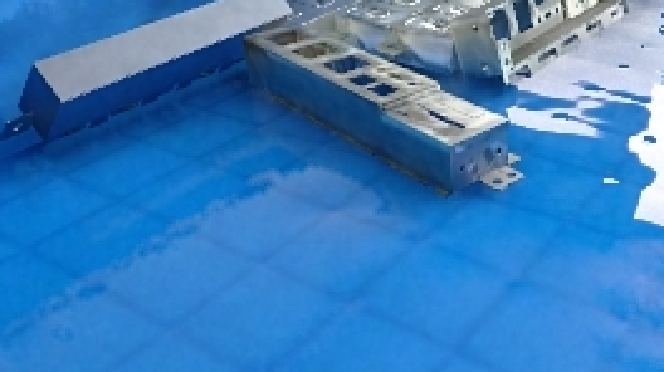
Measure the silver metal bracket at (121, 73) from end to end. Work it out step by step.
True size ≈ 11.5 cm
Opposite edges: (21, 110), (291, 11)
Apparent size = √((291 − 21)² + (110 − 11)²) = 288 px
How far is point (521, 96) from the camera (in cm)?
29.0
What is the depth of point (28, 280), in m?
0.20
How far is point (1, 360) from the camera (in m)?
0.17
